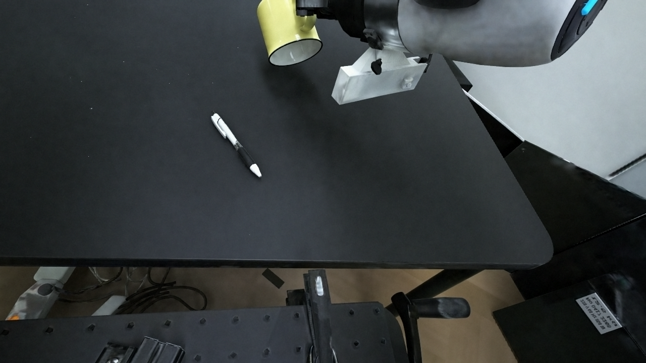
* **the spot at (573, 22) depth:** 7 in
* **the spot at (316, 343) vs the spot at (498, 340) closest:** the spot at (316, 343)
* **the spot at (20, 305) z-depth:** 31 in
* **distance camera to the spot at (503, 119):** 54 in
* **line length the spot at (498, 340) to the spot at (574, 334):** 11 in
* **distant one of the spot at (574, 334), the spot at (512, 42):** the spot at (574, 334)
